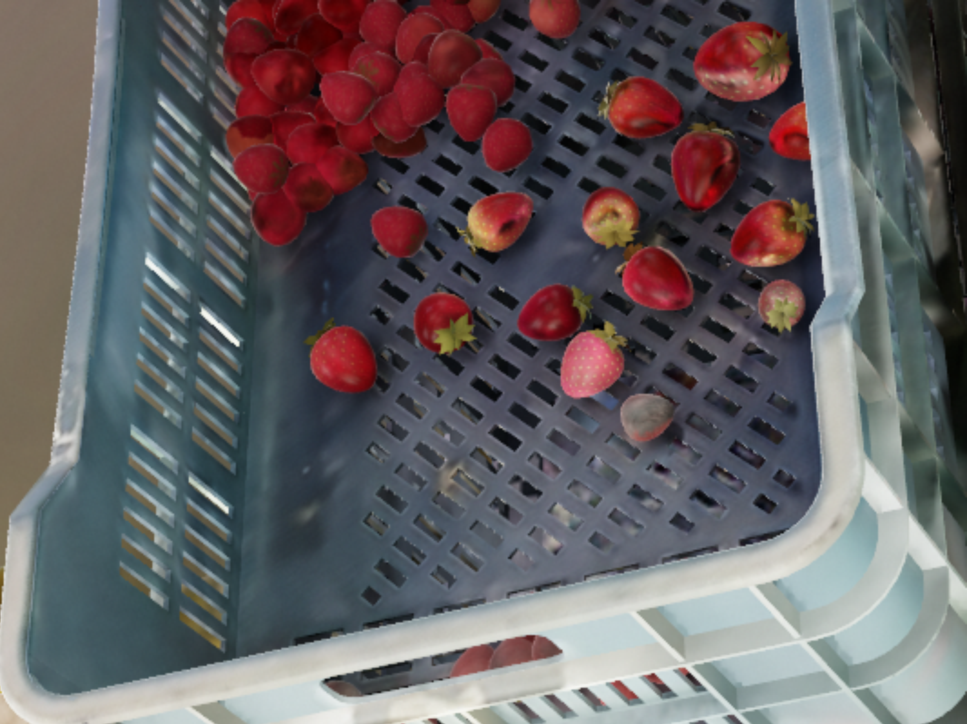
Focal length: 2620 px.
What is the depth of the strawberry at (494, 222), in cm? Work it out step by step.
Actual size ≈ 4.0 cm
Opposite edges: (464, 241), (531, 200)
Apparent size = sqrt((531 - 464)^2 + (241 - 200)^2) = 79 px
Depth = focal length * actual size / apparent size = 2620 * 4.0 / 79 = 132.7 cm
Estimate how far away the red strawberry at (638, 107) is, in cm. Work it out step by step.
Actual size ≈ 4.2 cm
Opposite edges: (599, 107), (682, 107)
Apparent size = 682 - 599 = 83 px
Depth = focal length * actual size / apparent size = 2620 * 4.2 / 83 = 132.6 cm
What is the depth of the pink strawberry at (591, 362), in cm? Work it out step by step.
Actual size ≈ 3.7 cm
Opposite edges: (564, 390), (618, 335)
Apparent size = sqrt((618 - 564)^2 + (390 - 335)^2) = 77 px
Depth = focal length * actual size / apparent size = 2620 * 3.7 / 77 = 125.9 cm
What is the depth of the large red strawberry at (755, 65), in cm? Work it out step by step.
Actual size ≈ 4.4 cm
Opposite edges: (704, 42), (785, 79)
Apparent size = sqrt((785 - 704)^2 + (79 - 42)^2) = 89 px
Depth = focal length * actual size / apparent size = 2620 * 4.4 / 89 = 129.5 cm
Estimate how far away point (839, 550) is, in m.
0.990
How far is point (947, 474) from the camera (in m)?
1.092
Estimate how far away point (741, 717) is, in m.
1.073
